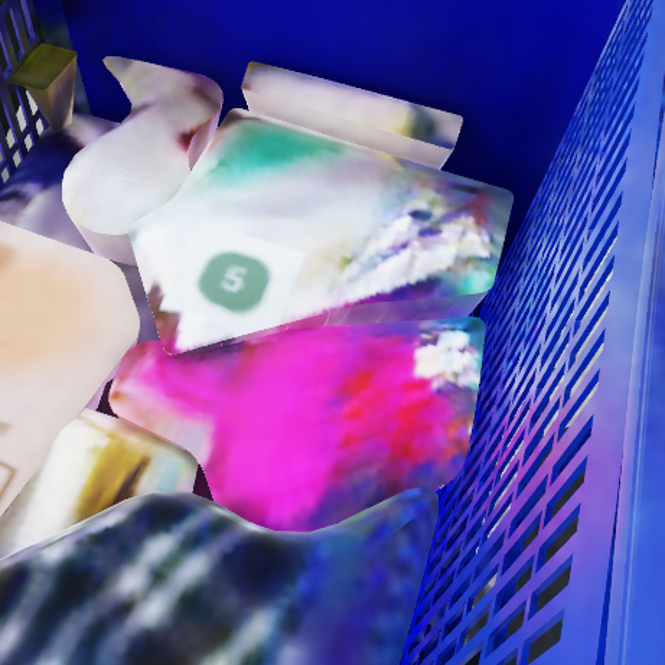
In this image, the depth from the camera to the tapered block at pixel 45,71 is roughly 22.2 in.
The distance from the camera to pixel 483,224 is 20.2 in.
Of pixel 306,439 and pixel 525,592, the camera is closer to pixel 525,592.
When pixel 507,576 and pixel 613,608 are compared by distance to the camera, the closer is pixel 613,608.
